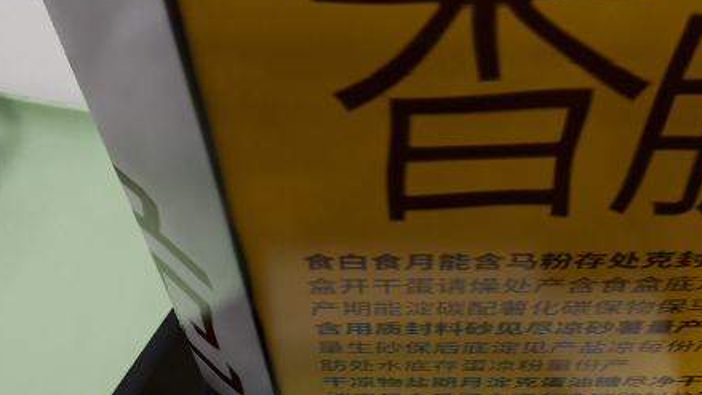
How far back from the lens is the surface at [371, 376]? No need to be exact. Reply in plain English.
In this image, the depth of the surface at [371, 376] is roughly 7 centimeters.
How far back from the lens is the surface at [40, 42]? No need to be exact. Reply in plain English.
In this image, the depth of the surface at [40, 42] is roughly 37 centimeters.
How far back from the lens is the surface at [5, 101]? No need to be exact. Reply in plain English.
In this image, the depth of the surface at [5, 101] is roughly 33 centimeters.
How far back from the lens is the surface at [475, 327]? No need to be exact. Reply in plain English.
In this image, the depth of the surface at [475, 327] is roughly 6 centimeters.
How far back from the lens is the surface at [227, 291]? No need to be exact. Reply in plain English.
In this image, the depth of the surface at [227, 291] is roughly 6 centimeters.
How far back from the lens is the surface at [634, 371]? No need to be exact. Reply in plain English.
In this image, the depth of the surface at [634, 371] is roughly 7 centimeters.
